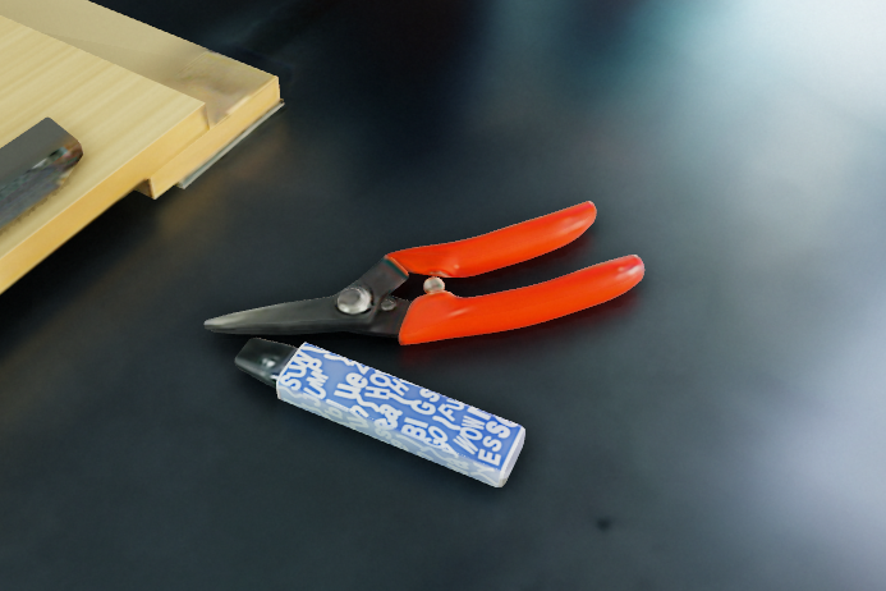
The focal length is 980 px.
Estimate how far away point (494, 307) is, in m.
0.370
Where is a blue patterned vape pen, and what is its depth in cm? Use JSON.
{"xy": [303, 381], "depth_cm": 34.6}
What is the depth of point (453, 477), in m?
0.336
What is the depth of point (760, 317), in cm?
39.0
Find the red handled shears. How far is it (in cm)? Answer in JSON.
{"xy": [450, 319], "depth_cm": 36.8}
